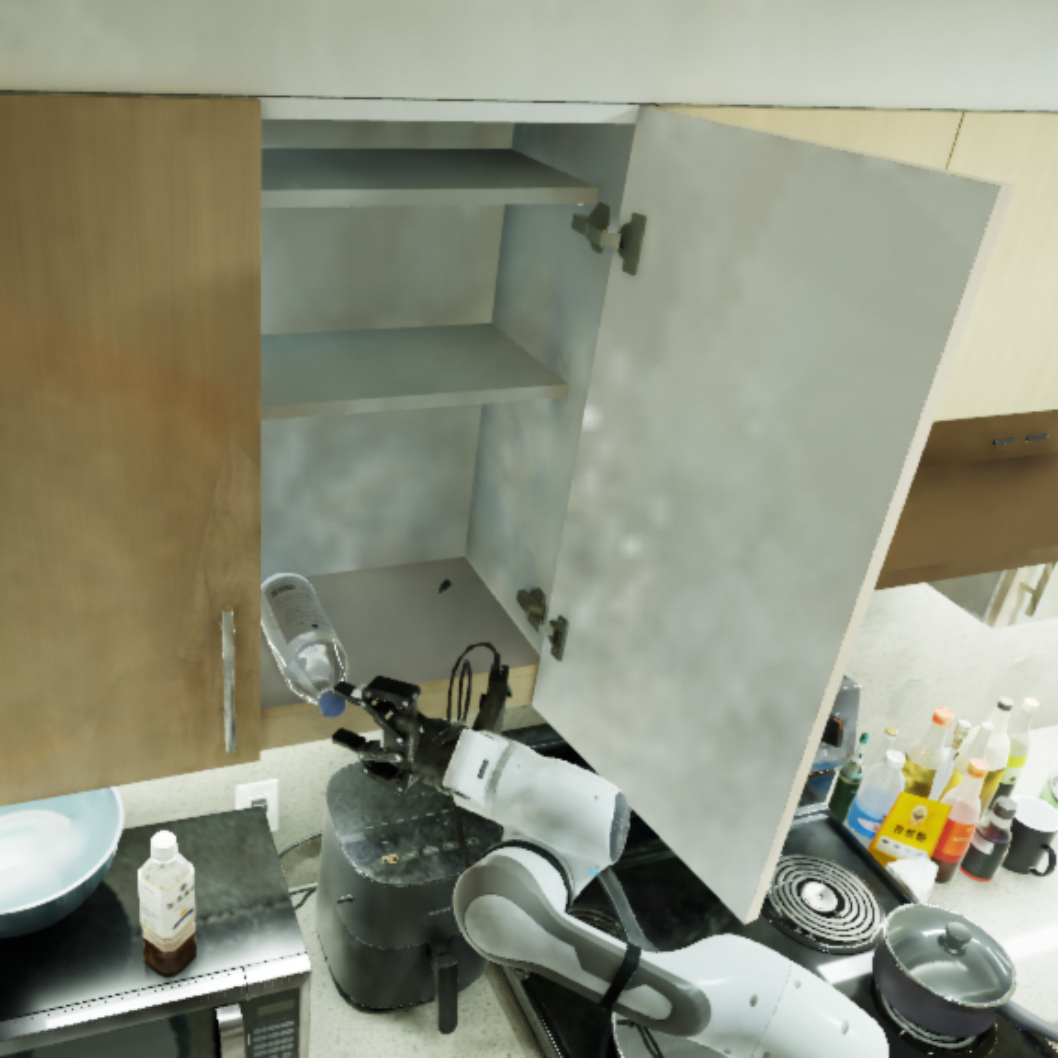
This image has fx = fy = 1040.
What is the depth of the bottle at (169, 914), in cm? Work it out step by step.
Actual span ≈ 6.9 cm
Edges: (140, 916), (194, 914)
Apparent span = √((194 - 140)² + (916 - 914)²) = 54 px
Depth = focal length × actual span / apparent span = 1040 × 6.9 / 54 = 132.9 cm
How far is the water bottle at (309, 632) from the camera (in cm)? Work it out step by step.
Actual span ≈ 8.2 cm
Edges: (271, 651), (330, 623)
Apparent span = √((330 - 271)² + (651 - 623)²) = 65 px
Depth = focal length × actual span / apparent span = 1040 × 8.2 / 65 = 131.2 cm
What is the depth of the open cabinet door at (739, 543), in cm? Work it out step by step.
Actual span ≈ 76.0 cm
Edges: (672, 850), (828, 143)
Apparent span = √((828 - 672)² + (850 - 143)²) = 724 px
Depth = focal length × actual span / apparent span = 1040 × 76.0 / 724 = 109.2 cm
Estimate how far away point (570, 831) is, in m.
1.05
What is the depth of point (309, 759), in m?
1.72
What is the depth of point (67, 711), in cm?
116.4
